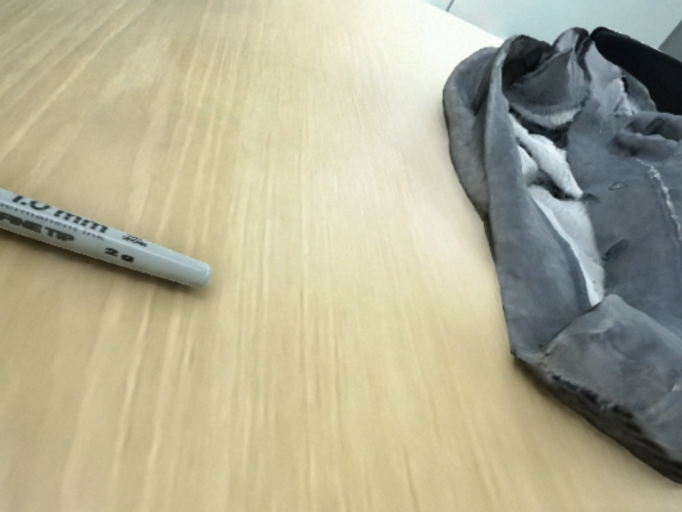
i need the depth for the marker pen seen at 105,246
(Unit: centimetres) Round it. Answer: 15
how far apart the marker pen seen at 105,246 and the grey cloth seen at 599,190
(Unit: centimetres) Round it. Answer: 28
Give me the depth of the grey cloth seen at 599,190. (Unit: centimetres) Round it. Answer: 30
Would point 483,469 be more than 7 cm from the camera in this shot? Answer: Yes
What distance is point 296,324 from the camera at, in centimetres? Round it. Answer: 17
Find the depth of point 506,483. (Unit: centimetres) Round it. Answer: 16
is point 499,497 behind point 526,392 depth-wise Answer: No
